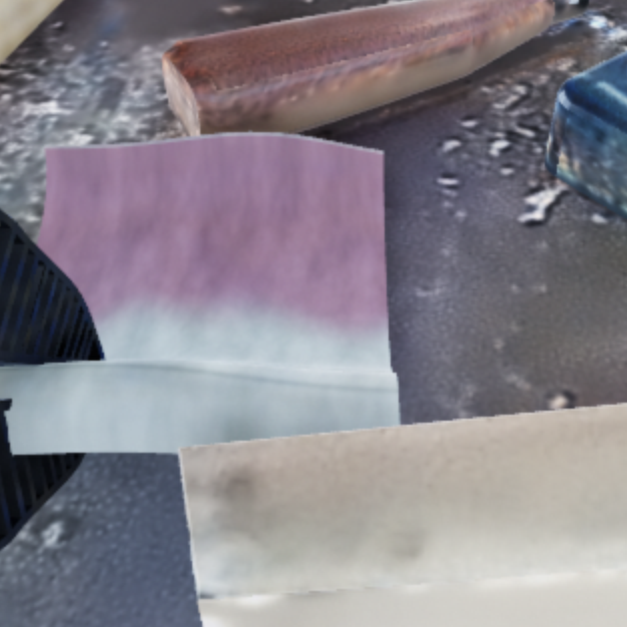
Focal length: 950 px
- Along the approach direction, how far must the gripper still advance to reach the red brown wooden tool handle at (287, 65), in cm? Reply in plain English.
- To be level with the red brown wooden tool handle at (287, 65), the gripper must still advance 9.0 centimeters.
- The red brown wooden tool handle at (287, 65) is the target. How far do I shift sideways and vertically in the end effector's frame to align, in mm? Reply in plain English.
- In the gripper's frame, pointing the fingers straight at the red brown wooden tool handle at (287, 65) calls for a shift of 22 millimeters right and 88 millimeters up.
